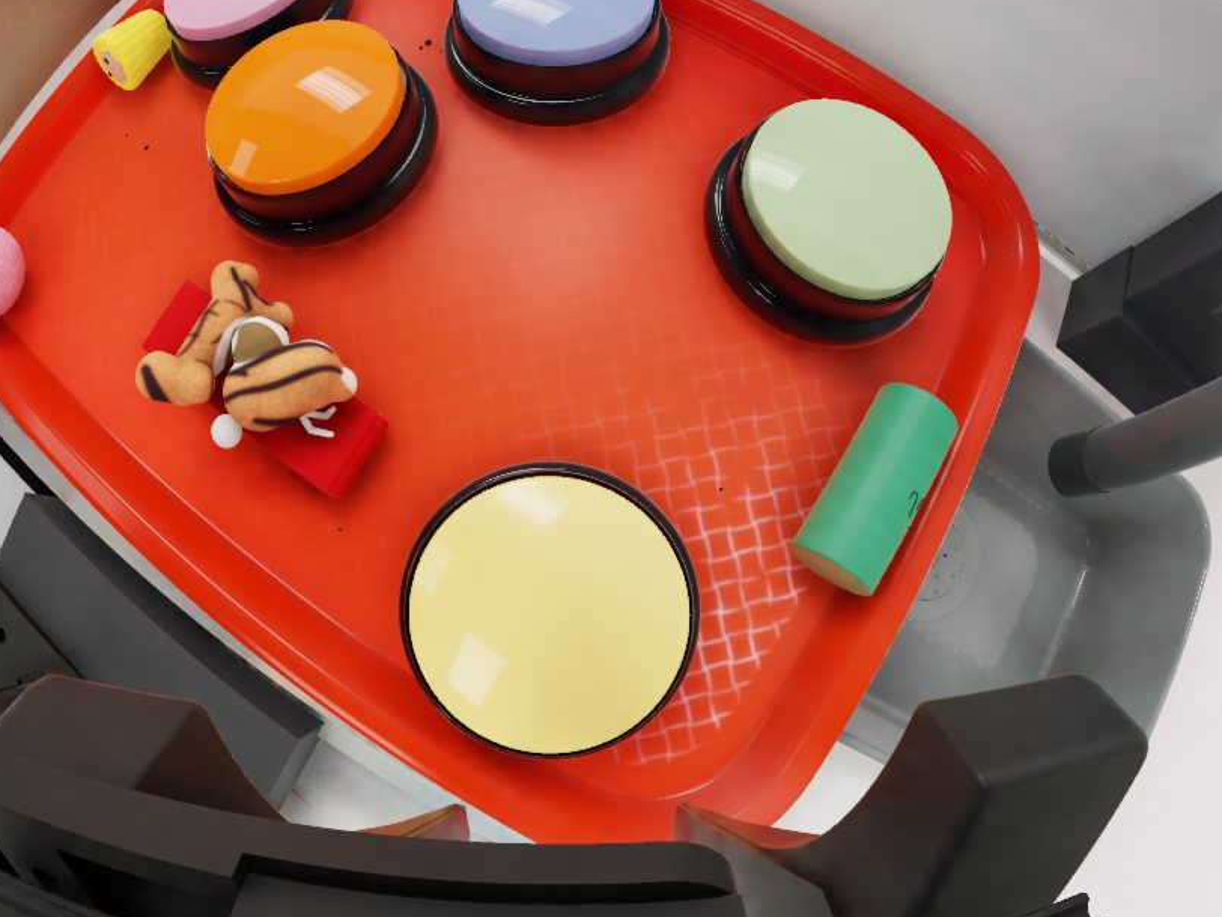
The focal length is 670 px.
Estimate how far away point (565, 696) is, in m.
0.153
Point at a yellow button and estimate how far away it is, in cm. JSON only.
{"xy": [518, 661], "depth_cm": 15.3}
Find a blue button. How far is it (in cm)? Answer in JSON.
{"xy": [533, 33], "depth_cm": 19.1}
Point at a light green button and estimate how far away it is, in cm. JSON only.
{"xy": [834, 185], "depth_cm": 18.2}
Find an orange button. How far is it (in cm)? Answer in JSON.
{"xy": [312, 97], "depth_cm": 18.1}
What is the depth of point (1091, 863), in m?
0.204
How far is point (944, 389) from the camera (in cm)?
21.1
